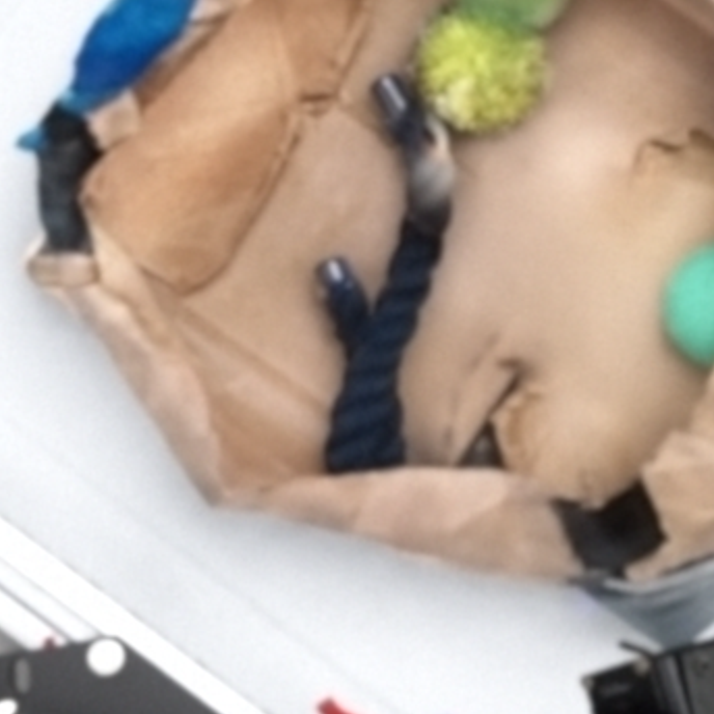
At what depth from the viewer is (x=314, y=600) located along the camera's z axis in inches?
41.71

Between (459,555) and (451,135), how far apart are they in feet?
0.57

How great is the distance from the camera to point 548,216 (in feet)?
3.49

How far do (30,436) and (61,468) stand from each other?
0.02 meters

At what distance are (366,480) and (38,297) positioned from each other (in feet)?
0.58

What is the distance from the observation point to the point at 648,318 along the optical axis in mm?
1061

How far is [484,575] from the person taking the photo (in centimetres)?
105.7

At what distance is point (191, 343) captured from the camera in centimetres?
106.6

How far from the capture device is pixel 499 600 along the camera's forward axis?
1057mm

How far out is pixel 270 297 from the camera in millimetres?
1067

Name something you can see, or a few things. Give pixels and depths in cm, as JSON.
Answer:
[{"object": "dark blue rope toy", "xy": [370, 424], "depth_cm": 104.5}, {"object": "green plush toy", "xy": [470, 63], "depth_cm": 102.6}]

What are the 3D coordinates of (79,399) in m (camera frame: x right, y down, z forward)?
(-0.098, 0.015, 1.068)

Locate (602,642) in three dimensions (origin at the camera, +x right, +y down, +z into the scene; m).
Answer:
(0.086, 0.100, 1.054)

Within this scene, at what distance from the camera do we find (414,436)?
41.76 inches

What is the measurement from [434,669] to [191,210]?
18.3cm
